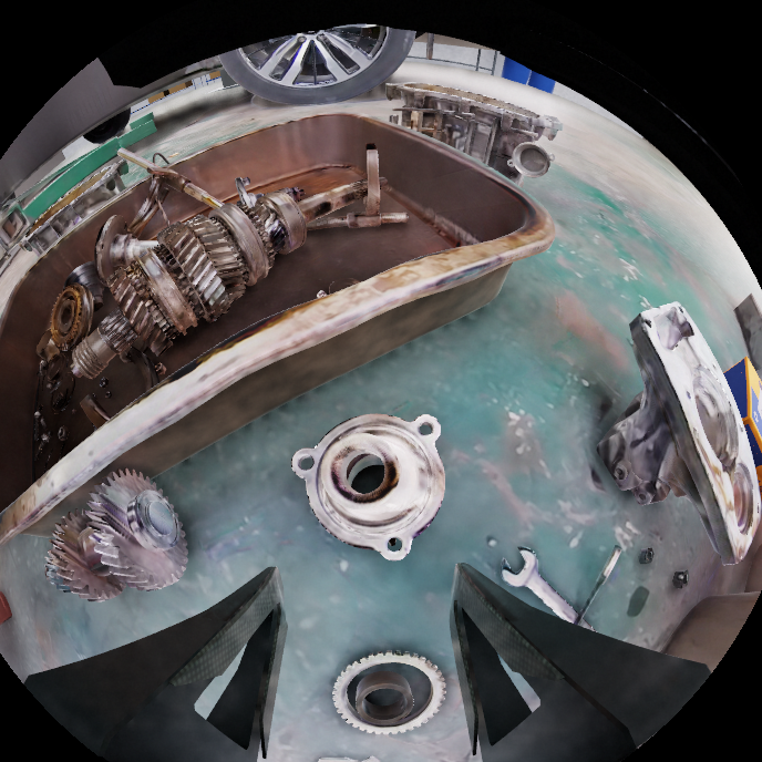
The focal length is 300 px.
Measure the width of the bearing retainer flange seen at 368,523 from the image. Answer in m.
0.079 m
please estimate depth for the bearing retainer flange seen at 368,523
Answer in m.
0.153 m
